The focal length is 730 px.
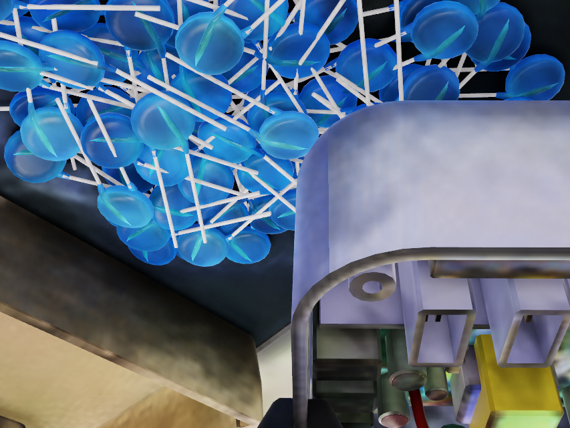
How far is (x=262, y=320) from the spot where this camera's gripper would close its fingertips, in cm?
11.7

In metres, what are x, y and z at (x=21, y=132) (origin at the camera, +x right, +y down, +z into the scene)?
(-0.057, -0.018, 0.160)

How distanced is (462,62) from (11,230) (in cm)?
11.3

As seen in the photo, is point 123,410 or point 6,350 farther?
point 123,410

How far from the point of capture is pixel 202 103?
0.512 ft

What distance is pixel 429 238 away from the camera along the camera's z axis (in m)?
0.076

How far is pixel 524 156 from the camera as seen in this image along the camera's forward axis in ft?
0.278

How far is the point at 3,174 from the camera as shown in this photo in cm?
18.1

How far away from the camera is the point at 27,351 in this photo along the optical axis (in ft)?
0.748

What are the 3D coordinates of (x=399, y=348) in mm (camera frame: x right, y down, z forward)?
(18, 21, 113)

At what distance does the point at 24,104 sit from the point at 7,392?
124 millimetres

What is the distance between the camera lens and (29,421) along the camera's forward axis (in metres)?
0.258

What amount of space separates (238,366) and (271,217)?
0.054 meters

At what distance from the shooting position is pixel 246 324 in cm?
23.2

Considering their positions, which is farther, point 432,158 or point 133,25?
point 133,25

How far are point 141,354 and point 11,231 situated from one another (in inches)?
1.76

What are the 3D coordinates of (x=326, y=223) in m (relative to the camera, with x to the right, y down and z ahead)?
(0.005, 0.001, 0.084)

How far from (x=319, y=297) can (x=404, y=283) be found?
2.6cm

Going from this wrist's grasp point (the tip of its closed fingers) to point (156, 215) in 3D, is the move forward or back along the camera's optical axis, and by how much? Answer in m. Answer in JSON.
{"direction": "forward", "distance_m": 0.066}

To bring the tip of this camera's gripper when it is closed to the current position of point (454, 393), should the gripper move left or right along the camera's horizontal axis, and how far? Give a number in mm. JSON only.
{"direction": "right", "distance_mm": 26}

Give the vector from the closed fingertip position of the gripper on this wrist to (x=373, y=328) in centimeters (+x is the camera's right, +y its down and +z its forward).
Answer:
(1.0, -1.7, -0.9)

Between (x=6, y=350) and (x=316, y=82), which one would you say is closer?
(x=316, y=82)

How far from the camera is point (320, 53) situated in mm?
152

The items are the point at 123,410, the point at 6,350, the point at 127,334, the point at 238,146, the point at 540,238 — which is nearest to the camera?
the point at 540,238

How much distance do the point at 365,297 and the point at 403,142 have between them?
0.019 meters

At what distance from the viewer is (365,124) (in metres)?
0.091

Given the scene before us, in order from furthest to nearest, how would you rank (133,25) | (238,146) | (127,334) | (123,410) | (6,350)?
(123,410) → (6,350) → (127,334) → (238,146) → (133,25)
